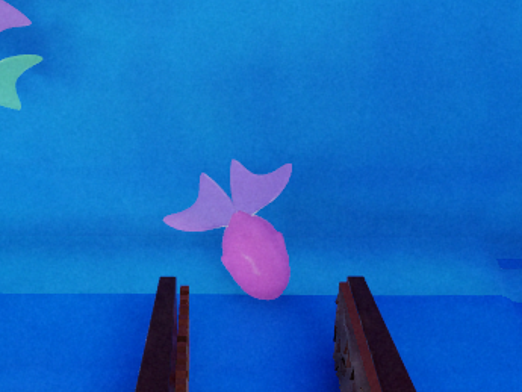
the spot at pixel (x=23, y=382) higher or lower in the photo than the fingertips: lower
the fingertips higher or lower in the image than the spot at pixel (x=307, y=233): lower
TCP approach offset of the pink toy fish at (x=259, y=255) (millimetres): 29
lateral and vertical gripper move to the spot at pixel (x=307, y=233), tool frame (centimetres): 1.9 right and 1.0 down
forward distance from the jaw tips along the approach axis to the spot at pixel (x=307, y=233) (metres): 0.063
